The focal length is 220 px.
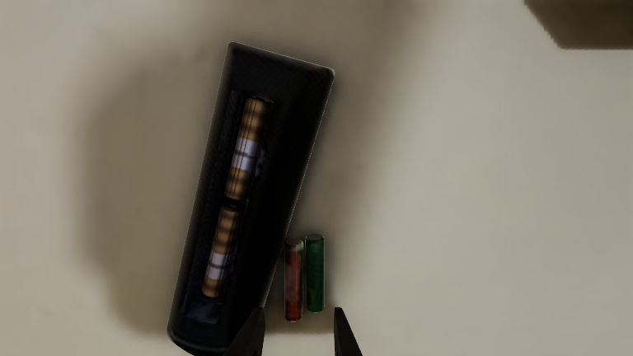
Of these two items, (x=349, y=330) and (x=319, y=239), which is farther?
(x=319, y=239)

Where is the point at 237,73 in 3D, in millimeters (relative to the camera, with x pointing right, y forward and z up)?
(-34, 96, 45)

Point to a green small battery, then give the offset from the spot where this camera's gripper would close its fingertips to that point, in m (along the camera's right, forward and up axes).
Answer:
(316, 273), offset (0.008, 0.015, 0.013)

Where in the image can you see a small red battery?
[293, 270]

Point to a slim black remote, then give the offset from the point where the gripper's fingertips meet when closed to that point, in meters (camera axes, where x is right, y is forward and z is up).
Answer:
(250, 129), offset (-0.022, -0.004, 0.086)

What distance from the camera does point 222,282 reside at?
112 mm

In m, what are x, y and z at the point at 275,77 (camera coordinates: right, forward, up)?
(-0.018, 0.096, 0.043)

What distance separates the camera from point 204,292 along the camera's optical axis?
11.1 cm

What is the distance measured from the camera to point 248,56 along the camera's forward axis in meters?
0.095

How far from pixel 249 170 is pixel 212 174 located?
0.017 m

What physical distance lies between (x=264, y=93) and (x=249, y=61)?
15 mm

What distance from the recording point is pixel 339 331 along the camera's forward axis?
8.5 centimetres

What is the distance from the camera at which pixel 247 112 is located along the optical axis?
0.099m

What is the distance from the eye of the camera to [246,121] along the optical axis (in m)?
0.100

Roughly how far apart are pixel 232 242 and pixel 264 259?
0.058ft

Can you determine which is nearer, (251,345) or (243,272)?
(251,345)

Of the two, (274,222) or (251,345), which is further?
(274,222)

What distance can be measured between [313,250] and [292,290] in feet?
0.085

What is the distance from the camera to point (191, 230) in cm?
10.8

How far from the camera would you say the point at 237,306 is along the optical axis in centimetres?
11.1
